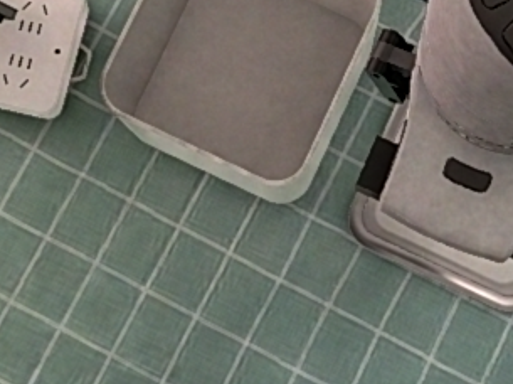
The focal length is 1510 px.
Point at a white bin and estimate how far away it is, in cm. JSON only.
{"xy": [280, 17], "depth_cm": 106.8}
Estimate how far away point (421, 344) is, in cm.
101.6
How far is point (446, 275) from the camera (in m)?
1.019
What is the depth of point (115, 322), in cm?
102.0
